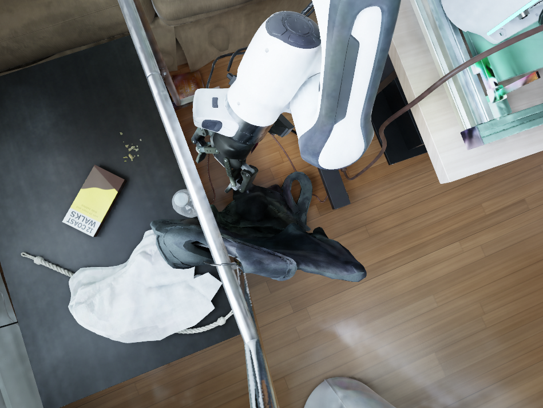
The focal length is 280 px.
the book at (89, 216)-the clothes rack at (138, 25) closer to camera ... the clothes rack
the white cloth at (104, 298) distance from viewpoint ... 640 millimetres
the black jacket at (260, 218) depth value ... 1122 millimetres
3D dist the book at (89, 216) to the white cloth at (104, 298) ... 219 millimetres
